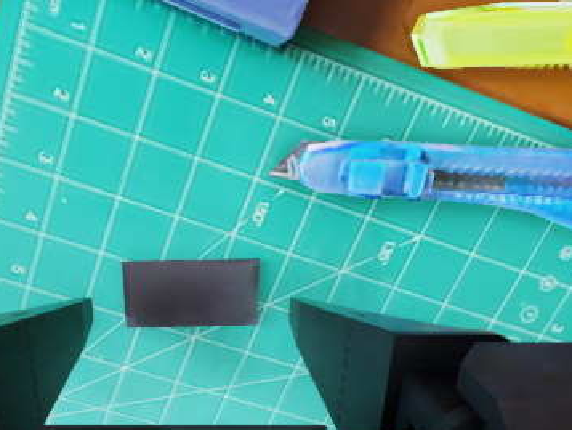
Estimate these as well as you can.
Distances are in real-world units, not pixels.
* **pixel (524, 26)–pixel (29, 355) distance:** 19.9 centimeters.
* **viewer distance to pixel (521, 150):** 18.6 centimeters.
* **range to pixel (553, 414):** 8.3 centimeters.
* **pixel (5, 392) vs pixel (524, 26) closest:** Pixel (5, 392).
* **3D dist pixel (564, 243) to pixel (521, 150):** 5.5 centimeters.
